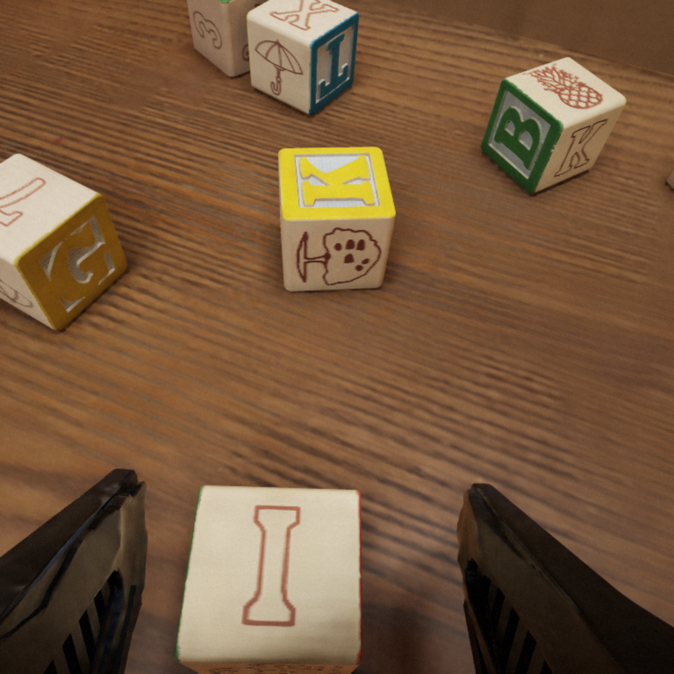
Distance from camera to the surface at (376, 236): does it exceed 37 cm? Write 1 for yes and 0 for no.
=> 0
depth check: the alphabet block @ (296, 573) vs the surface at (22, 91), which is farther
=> the surface at (22, 91)
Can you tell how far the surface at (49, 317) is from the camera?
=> 15.4 cm
